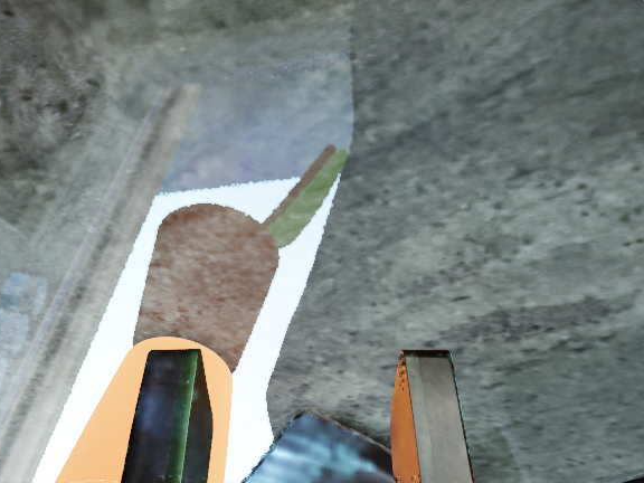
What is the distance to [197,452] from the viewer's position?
0.10m

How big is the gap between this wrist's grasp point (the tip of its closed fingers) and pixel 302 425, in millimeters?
304

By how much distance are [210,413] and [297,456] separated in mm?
328

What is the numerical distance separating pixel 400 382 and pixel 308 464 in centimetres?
34.8

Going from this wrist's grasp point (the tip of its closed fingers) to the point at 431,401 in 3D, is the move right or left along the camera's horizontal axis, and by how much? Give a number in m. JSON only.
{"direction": "right", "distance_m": 0.017}

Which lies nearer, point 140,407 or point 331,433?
point 140,407

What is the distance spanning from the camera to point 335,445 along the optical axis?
0.41 meters

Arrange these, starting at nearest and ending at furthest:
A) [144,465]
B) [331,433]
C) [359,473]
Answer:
1. [144,465]
2. [331,433]
3. [359,473]

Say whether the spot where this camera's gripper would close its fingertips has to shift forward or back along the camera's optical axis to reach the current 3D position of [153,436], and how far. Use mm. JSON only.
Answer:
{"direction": "back", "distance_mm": 18}

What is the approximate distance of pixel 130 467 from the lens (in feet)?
0.29

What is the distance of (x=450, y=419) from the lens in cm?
9.3

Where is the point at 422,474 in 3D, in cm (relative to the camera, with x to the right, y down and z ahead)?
(1.2, 2.8, 8.8)

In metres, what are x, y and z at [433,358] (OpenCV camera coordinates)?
(0.015, 0.016, 0.100)

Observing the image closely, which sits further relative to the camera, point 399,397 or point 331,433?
point 331,433

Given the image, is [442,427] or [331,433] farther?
[331,433]

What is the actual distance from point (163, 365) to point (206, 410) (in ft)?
0.04

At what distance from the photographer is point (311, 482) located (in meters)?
0.44

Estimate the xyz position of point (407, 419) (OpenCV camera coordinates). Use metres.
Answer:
(0.011, 0.024, 0.097)

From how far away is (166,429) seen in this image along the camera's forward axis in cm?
9.1

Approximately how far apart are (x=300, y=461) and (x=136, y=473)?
0.36 metres

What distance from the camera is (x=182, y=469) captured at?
0.288 feet

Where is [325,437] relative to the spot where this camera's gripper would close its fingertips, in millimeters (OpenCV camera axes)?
(5, 87, 293)

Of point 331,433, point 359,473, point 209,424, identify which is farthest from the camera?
point 359,473

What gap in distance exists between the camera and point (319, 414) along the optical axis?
1.288 ft

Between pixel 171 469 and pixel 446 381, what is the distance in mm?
37

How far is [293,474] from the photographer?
0.44 m
